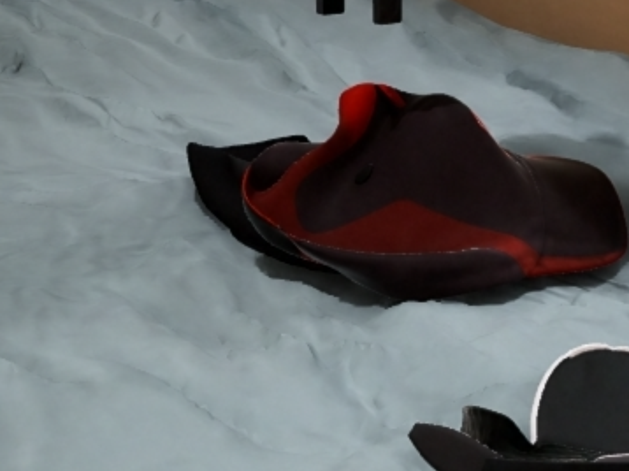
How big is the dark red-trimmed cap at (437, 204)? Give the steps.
Real span ≈ 22.0 cm
Opposite edges: (298, 142), (582, 270)
Span in pixels = √((582 − 298)² + (270 − 142)²) = 312 px
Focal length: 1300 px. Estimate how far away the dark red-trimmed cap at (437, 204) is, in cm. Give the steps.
Depth = focal length × real span ÷ span in pixels = 1300 × 22.0 ÷ 312 = 91.7 cm
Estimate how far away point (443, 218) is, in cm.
89.4
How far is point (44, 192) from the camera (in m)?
1.024
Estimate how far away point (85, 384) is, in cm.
72.2
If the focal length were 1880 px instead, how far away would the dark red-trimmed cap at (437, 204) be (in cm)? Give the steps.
Depth = focal length × real span ÷ span in pixels = 1880 × 22.0 ÷ 312 = 132.6 cm
